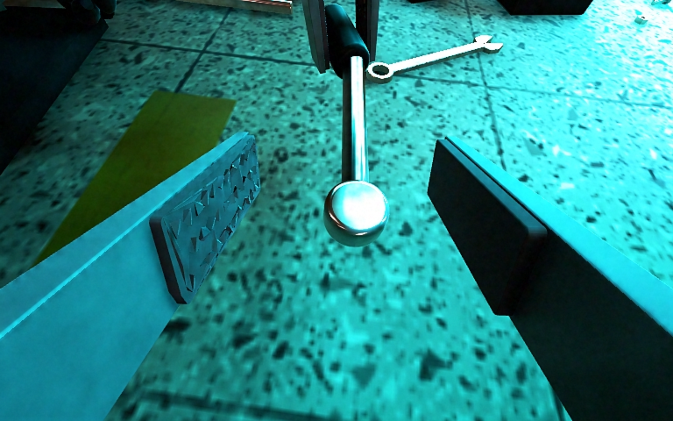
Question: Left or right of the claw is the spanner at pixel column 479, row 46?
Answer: right

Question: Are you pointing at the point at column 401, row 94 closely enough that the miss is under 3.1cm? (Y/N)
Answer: N

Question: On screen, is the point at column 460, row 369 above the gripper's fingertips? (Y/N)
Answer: N

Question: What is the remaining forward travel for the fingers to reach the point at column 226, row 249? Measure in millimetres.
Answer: approximately 64mm

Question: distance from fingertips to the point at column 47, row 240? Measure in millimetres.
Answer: approximately 221mm

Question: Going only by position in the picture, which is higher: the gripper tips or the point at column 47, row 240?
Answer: the gripper tips

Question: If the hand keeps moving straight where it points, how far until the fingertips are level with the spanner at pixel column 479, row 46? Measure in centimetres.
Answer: approximately 29.6cm

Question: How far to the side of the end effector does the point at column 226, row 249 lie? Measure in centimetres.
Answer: left 8.0cm

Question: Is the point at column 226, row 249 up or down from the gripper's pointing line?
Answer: down

